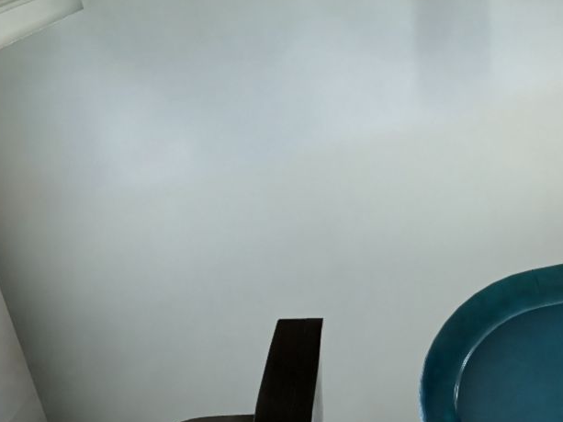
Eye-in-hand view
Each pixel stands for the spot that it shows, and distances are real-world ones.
### What distance is there between the point at 444,387 and the point at 421,390?
0.4 cm.

### Distance between the point at 517,294 and the point at 272,411 please
3.8 cm.

### Compute the depth of the point at 421,390 in camera coordinates.
15.0 cm.

### Along the viewing direction, how far away is the point at 272,411?
13.0 cm.

### Let me know the depth of the point at 517,294.
14.4 cm.

